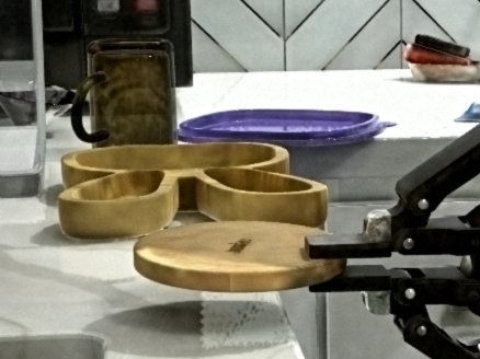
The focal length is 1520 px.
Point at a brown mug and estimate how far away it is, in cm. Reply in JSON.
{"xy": [143, 91], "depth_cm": 121.1}
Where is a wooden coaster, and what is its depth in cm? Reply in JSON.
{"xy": [194, 267], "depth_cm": 66.0}
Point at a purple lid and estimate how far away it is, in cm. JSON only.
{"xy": [250, 124], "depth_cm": 139.4}
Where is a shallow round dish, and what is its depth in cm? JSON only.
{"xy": [478, 70], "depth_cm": 180.0}
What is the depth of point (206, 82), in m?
1.816
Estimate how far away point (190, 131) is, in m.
1.300
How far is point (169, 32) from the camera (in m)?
1.485
